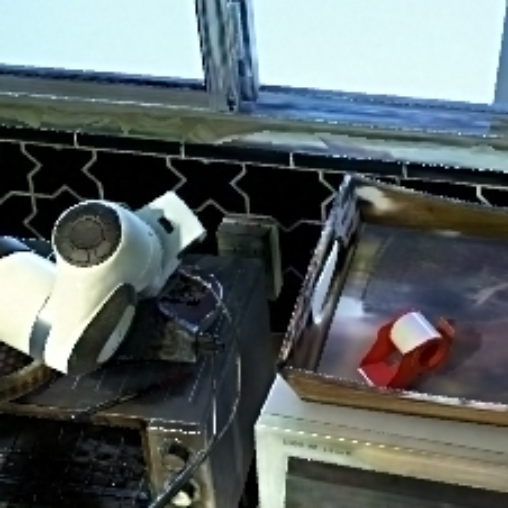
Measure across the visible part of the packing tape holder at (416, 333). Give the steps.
True span: about 11.2 cm
Edges: (365, 377), (446, 321)
Span in the image = sqrt((446 - 365)^2 + (377 - 321)^2) = 98 px
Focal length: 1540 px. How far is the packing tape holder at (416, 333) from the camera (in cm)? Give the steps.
Depth = focal length * true span / span in the image = 1540 * 11.2 / 98 = 176.0 cm
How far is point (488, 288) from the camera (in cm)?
185.1
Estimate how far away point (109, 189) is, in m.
2.164
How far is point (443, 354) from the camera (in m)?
1.711
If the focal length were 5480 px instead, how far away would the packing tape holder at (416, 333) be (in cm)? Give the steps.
Depth = focal length * true span / span in the image = 5480 * 11.2 / 98 = 626.3 cm
